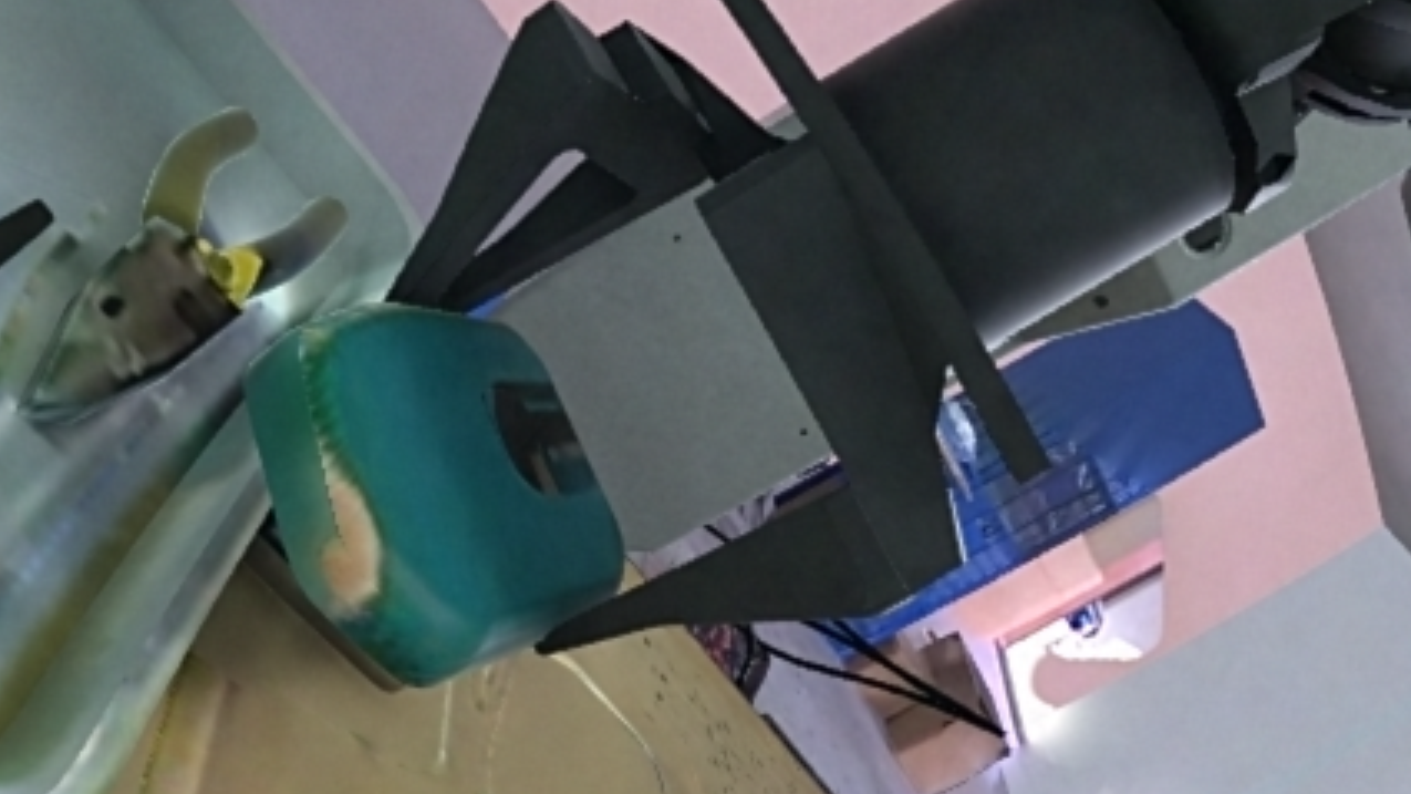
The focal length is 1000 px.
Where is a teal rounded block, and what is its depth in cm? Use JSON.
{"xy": [396, 480], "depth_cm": 15.7}
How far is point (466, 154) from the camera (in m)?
0.17
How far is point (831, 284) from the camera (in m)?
0.15
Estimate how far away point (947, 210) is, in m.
0.15
